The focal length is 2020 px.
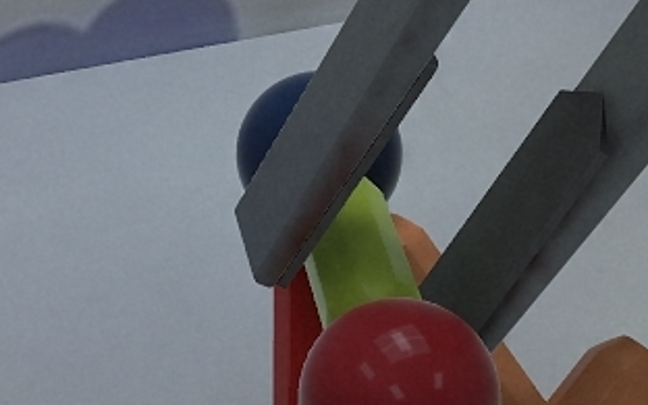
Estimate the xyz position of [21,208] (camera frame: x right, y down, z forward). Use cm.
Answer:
(-8.7, 0.2, 57.9)

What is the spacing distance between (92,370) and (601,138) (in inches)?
7.83

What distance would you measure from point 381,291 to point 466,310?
23mm

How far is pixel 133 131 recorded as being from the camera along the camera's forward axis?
619 mm

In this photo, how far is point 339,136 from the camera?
344 mm

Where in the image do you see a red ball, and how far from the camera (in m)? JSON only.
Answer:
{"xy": [391, 376], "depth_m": 0.327}

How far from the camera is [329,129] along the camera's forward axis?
0.35m

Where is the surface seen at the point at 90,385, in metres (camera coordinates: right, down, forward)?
(-0.059, 0.046, 0.510)

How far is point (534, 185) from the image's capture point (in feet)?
1.21

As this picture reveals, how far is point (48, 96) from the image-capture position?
636mm

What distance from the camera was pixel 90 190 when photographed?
0.59 m

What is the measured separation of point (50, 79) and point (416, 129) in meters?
0.12

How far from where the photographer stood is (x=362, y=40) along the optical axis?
0.35 metres

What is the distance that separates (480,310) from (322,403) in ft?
0.16

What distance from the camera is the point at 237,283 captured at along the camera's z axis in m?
0.55
